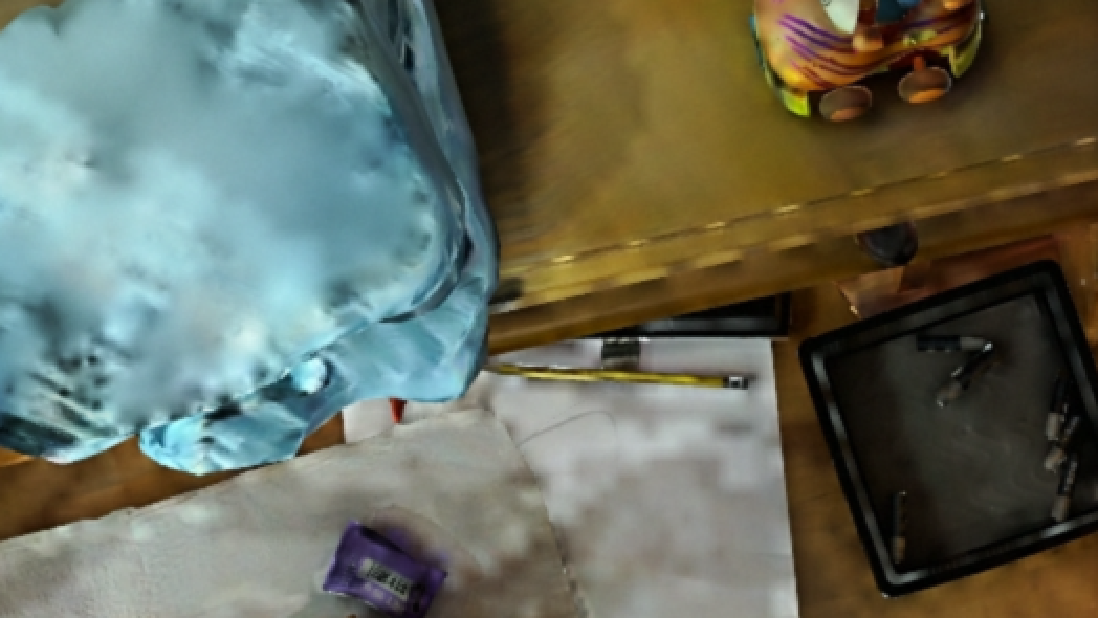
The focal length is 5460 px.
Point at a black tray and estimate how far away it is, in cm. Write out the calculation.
Location: (967, 474)
Edges: (925, 297), (1013, 561)
Span in pixels = √((1013 - 925)² + (561 - 297)²) = 278 px
Physical span ≈ 17.2 cm
Distance = focal length × physical span / span in pixels = 5460 × 17.2 / 278 = 337.8 cm
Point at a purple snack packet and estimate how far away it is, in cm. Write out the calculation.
Location: (384, 575)
Edges: (335, 553), (431, 601)
Span in pixels = √((431 - 335)² + (601 - 553)²) = 107 px
Physical span ≈ 6.8 cm
Distance = focal length × physical span / span in pixels = 5460 × 6.8 / 107 = 347.0 cm
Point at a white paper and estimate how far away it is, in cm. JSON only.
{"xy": [631, 459], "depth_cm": 345.5}
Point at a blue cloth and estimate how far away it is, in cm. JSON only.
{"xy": [191, 229], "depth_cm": 298.1}
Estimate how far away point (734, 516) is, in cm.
344.5
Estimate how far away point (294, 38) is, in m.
2.975
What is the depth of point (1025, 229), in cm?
310.5
